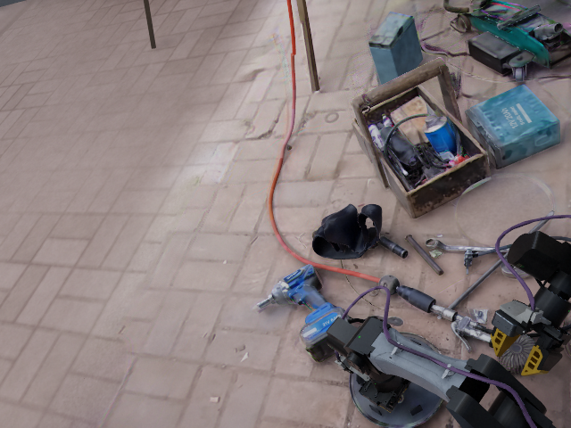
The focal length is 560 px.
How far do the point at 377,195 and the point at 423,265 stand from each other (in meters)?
0.271

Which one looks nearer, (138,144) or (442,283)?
(442,283)

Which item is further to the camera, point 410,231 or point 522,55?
point 522,55

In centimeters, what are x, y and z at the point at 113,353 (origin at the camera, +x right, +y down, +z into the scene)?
(-46.1, 37.5, 151.1)

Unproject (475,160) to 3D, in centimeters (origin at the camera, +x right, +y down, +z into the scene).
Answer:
(45.5, -12.9, 134.4)

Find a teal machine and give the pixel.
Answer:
(524,30)

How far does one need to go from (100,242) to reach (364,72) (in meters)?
1.048

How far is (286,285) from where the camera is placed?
135.1 cm

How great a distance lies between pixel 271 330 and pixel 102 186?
3.349ft

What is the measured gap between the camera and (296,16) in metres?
2.338

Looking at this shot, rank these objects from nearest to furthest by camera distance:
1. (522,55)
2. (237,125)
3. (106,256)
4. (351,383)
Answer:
(351,383) < (522,55) < (106,256) < (237,125)

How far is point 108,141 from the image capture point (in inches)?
89.02

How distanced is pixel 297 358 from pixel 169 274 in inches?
20.66

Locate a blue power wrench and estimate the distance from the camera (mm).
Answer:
[302, 282], 1344 mm

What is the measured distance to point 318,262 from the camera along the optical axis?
1.444 m

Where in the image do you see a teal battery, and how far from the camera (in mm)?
[514, 131], 1377 mm

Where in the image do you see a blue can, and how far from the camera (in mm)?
(443, 135), 1408 mm

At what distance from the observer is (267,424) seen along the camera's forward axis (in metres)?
1.208

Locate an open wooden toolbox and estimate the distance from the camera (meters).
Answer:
(426,201), 1.384 meters

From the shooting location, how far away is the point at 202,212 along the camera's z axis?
68.91 inches

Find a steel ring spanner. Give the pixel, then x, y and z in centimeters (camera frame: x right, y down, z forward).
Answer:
(436, 243), at (35.4, 7.0, 131.4)

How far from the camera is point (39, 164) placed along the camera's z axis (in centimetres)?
235.4

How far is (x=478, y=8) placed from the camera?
67.83 inches
